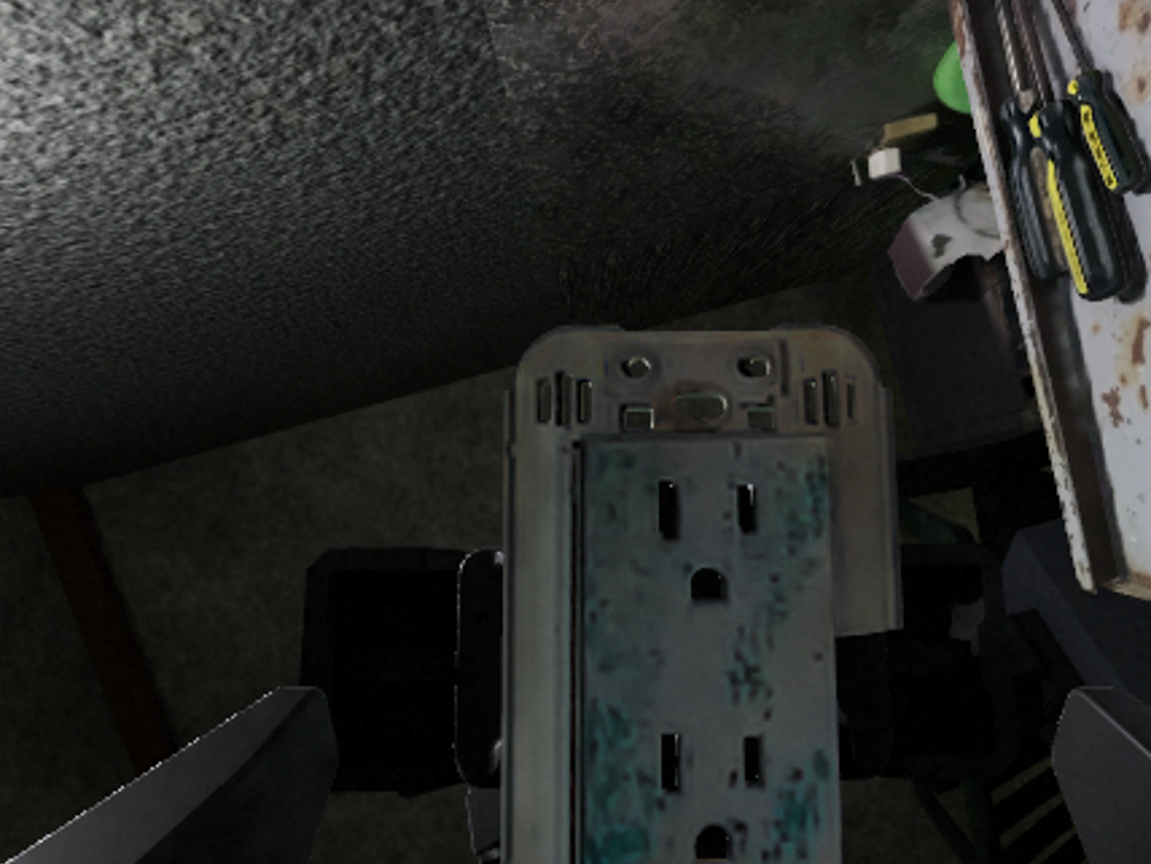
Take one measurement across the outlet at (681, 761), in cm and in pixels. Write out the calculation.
True span: about 5.3 cm
Edges: (500, 760), (838, 763)
Apparent span = sqrt((838 - 500)^2 + (763 - 760)^2) = 338 px
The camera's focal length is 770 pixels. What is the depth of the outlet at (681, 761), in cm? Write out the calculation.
Distance = focal length * true span / apparent span = 770 * 5.3 / 338 = 12.1 cm
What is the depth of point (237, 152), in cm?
52.8
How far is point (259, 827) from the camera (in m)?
0.064
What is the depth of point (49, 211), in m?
0.537
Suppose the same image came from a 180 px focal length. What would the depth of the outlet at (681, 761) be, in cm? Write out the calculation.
Distance = focal length * true span / apparent span = 180 * 5.3 / 338 = 2.8 cm
